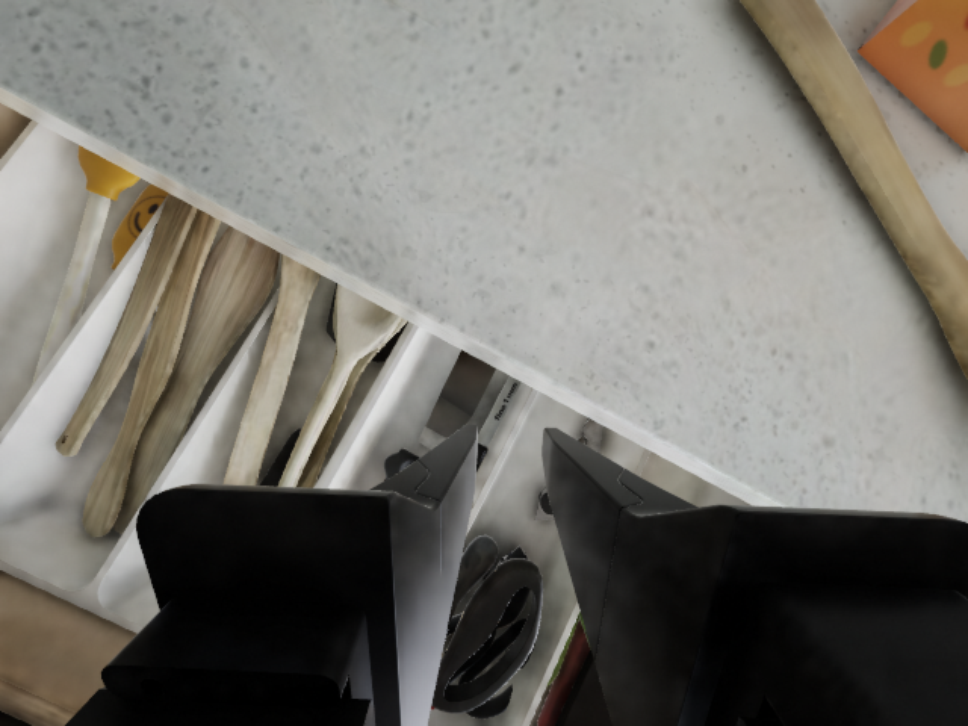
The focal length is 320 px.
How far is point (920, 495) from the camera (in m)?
0.13
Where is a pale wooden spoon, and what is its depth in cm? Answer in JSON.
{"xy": [351, 312], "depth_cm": 20.7}
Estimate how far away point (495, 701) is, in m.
0.23
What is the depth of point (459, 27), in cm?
12.4
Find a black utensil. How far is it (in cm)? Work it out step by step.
Position in the image: (474, 620)
Opposite edges: (458, 624), (527, 656)
Apparent size = sqrt((527 - 458)^2 + (656 - 624)^2) = 76 px
Real size: about 4.9 cm
Depth = focal length * real size / apparent size = 320 * 4.9 / 76 = 20.6 cm
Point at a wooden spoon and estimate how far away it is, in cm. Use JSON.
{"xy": [206, 227], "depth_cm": 21.0}
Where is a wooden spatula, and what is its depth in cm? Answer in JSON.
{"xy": [819, 56], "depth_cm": 12.4}
